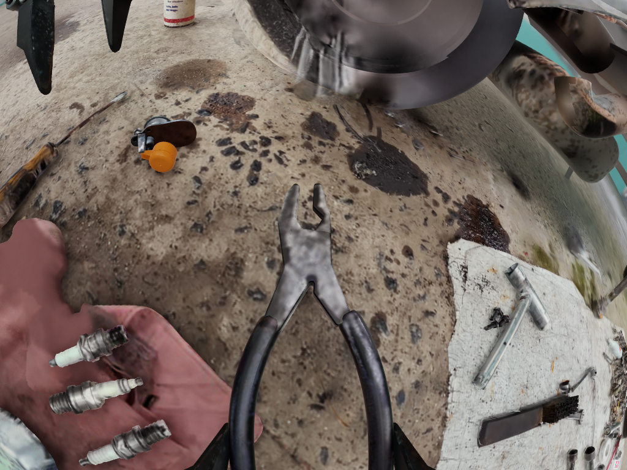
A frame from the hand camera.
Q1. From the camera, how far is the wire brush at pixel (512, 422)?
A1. Roughly 19.8 cm

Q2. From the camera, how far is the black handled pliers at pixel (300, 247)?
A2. Roughly 12.4 cm

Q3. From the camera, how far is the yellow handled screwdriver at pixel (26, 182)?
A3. Roughly 16.2 cm

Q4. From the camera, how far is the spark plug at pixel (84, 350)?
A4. Roughly 12.5 cm

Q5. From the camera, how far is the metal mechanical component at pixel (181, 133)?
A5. Roughly 24.1 cm

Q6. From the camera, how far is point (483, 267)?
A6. Roughly 29.9 cm

